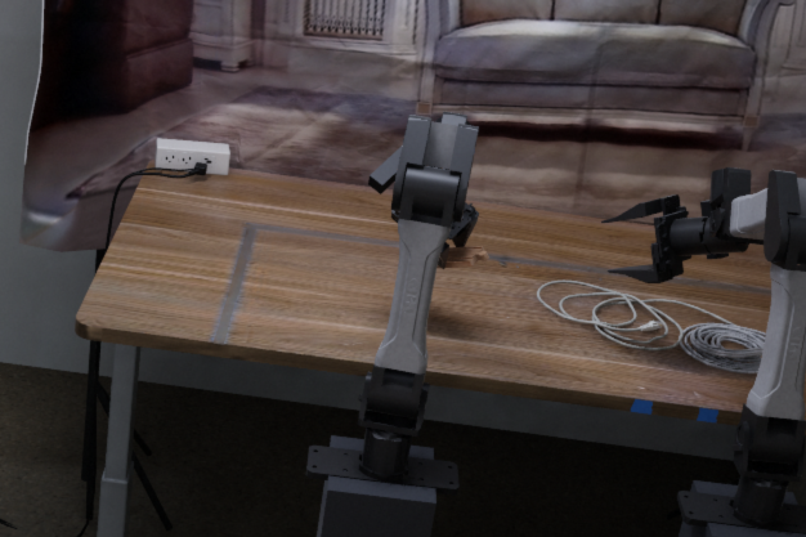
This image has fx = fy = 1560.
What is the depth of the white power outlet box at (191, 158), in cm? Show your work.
Physical size ~ 13.7 cm
Edge pixels: (154, 155), (228, 161)
Size in the image = sqrt((228 - 154)**2 + (161 - 155)**2) = 74 px
Depth = focal length * physical size / size in the image = 1560 * 13.7 / 74 = 288.8 cm
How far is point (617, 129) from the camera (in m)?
2.922
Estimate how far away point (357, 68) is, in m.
2.840
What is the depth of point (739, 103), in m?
2.895
